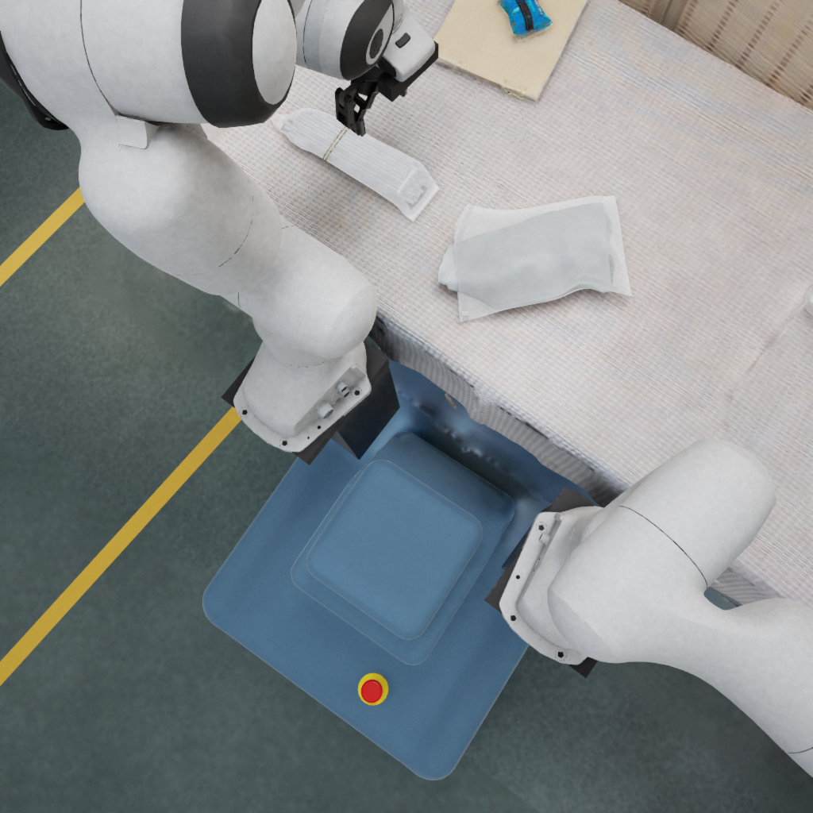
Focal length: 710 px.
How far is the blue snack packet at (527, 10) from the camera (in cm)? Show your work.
True span ≈ 5.8 cm
Edge pixels: (509, 19), (539, 5)
Apparent span = √((539 − 509)² + (19 − 5)²) = 33 px
Depth = focal length × true span ÷ apparent span = 710 × 5.8 ÷ 33 = 124.8 cm
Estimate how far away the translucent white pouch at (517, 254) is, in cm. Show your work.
True span ≈ 26.2 cm
Edge pixels: (455, 264), (622, 239)
Apparent span = √((622 − 455)² + (264 − 239)²) = 169 px
Depth = focal length × true span ÷ apparent span = 710 × 26.2 ÷ 169 = 110.1 cm
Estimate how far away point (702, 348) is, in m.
1.100
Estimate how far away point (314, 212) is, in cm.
118.7
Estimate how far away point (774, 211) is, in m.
1.145
